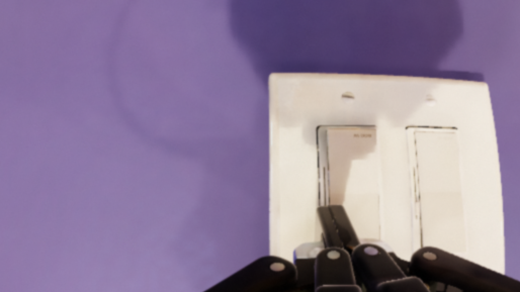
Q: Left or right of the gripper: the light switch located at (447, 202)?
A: right
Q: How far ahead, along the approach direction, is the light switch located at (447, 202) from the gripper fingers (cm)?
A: 1.4 centimeters
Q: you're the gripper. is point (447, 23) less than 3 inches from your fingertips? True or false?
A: false
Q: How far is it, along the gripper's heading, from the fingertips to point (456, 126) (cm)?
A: 3.5 centimeters
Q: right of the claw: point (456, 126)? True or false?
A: true
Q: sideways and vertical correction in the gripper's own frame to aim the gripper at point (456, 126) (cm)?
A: right by 7.5 centimeters, up by 3.9 centimeters
